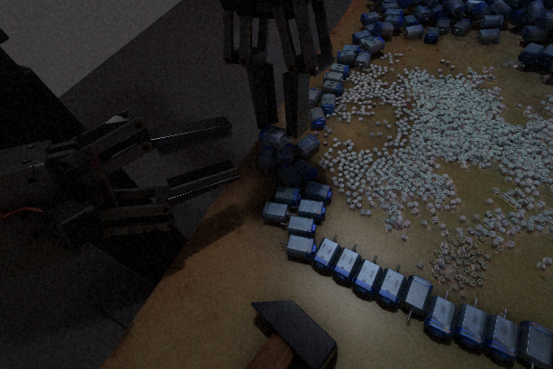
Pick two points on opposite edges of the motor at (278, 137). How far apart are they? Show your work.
Real size: about 3.4 cm
Edge pixels: (259, 133), (293, 140)
Size in the image = sqrt((293 - 259)^2 + (140 - 133)^2) = 35 px
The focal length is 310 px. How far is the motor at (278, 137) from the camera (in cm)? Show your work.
Depth = focal length * real size / size in the image = 310 * 3.4 / 35 = 30.1 cm
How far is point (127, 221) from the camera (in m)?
0.761
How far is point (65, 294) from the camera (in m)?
1.104
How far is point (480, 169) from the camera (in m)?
0.329
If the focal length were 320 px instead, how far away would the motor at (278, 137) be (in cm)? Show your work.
Depth = focal length * real size / size in the image = 320 * 3.4 / 35 = 31.1 cm
